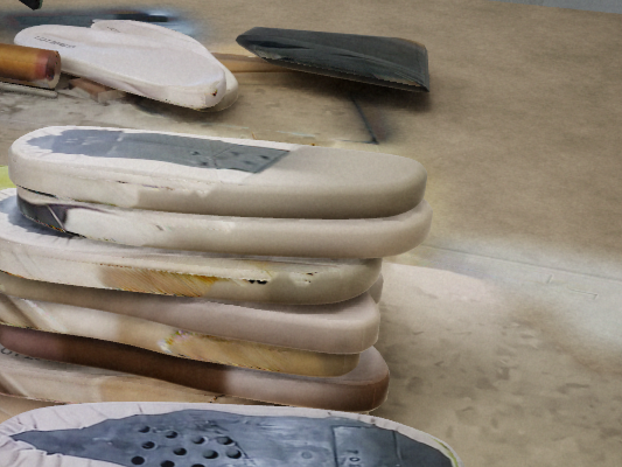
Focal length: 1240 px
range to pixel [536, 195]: 118.6 centimetres
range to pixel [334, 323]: 74.6 centimetres
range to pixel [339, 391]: 76.7 centimetres
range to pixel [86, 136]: 80.3 centimetres
